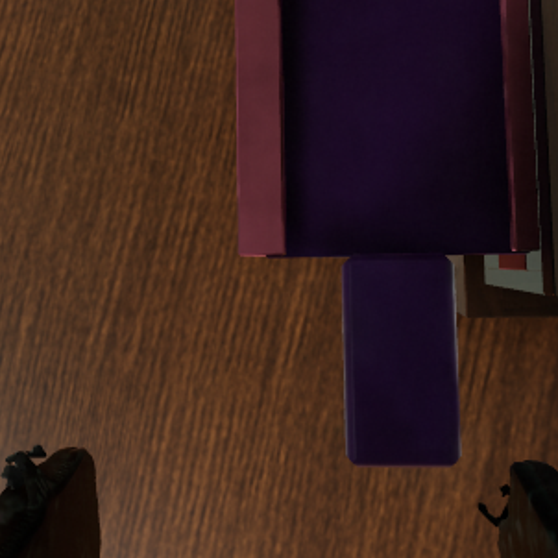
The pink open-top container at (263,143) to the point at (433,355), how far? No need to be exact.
0.03 m
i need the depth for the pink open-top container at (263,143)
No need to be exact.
0.11 m
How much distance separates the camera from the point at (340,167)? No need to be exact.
0.12 m
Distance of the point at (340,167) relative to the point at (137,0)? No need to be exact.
0.13 m
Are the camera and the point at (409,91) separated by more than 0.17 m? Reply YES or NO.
NO
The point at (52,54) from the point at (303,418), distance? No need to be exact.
0.11 m
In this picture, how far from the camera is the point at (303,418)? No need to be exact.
0.22 m
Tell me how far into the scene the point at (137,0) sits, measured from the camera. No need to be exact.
0.23 m
